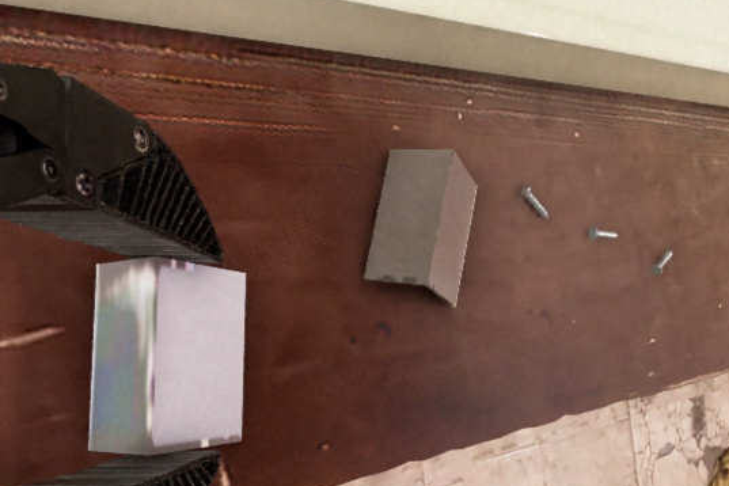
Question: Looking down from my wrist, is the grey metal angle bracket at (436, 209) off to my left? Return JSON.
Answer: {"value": false}

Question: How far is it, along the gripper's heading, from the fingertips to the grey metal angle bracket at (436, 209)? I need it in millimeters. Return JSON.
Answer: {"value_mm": 55}

